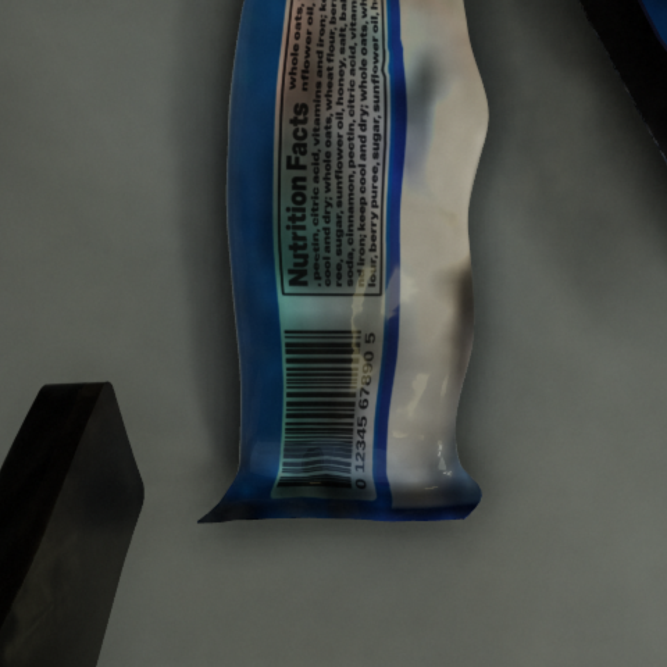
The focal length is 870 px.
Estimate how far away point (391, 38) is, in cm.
16.2
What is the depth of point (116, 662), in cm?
16.8
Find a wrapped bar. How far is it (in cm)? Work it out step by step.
Location: (352, 439)
Edge pixels: (229, 260), (470, 264)
Span in the image = √((470 - 229)² + (264 - 260)²) = 241 px
Physical span ≈ 4.6 cm
Depth = focal length × physical span / span in the image = 870 × 4.6 / 241 = 16.6 cm
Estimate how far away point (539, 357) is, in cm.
18.6
